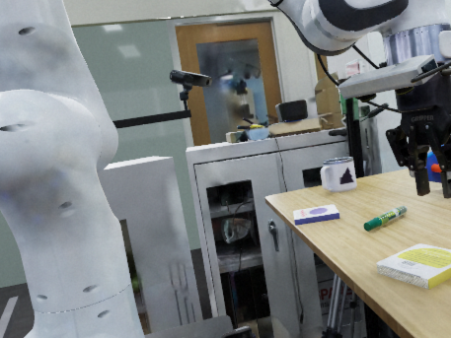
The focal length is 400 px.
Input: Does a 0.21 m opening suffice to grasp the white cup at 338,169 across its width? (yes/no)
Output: Yes
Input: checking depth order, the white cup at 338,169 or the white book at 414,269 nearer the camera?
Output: The white book
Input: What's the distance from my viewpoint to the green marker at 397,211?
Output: About 0.807 m
